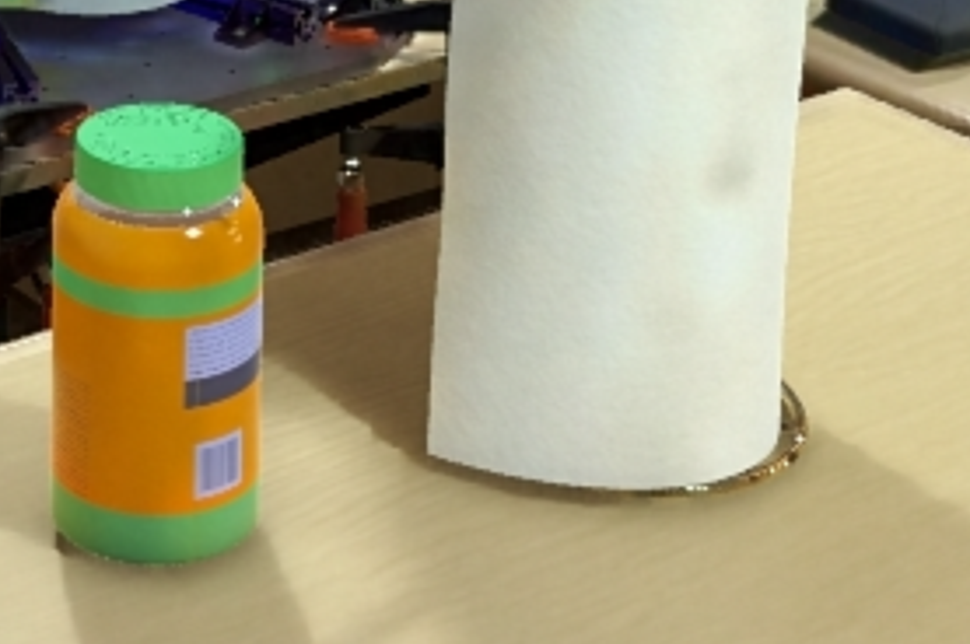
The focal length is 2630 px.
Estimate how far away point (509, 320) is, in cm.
117.4
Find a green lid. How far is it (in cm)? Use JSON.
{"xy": [138, 148], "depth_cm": 107.8}
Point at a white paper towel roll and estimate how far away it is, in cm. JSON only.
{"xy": [691, 96], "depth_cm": 113.1}
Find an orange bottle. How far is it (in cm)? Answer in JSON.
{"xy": [169, 316], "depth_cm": 107.1}
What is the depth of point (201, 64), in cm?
174.0
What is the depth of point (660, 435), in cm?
116.4
